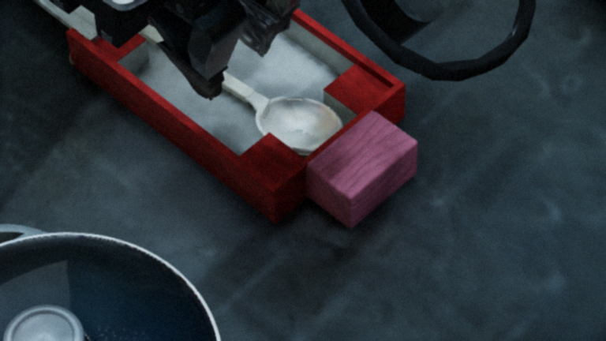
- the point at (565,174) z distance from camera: 72 cm
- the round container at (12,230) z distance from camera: 65 cm
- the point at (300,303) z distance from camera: 68 cm
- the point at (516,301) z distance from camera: 68 cm
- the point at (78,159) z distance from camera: 73 cm
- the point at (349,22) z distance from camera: 77 cm
